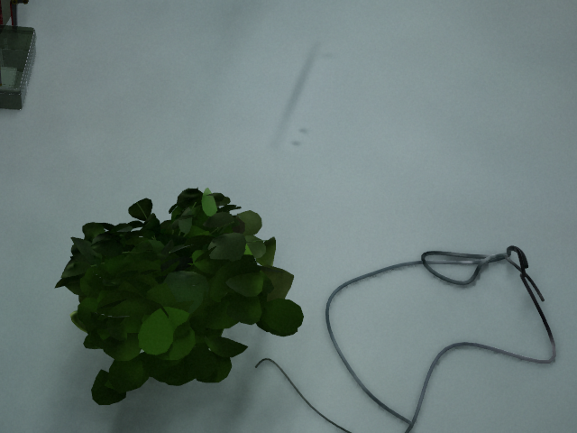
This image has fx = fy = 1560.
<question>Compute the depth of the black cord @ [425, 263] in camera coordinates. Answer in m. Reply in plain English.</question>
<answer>The black cord @ [425, 263] sits about 2.59 m away.</answer>
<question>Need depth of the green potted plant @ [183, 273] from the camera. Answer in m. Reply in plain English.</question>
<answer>Maybe 2.23 m.</answer>
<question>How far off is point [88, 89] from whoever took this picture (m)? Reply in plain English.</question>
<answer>2.83 m or so.</answer>
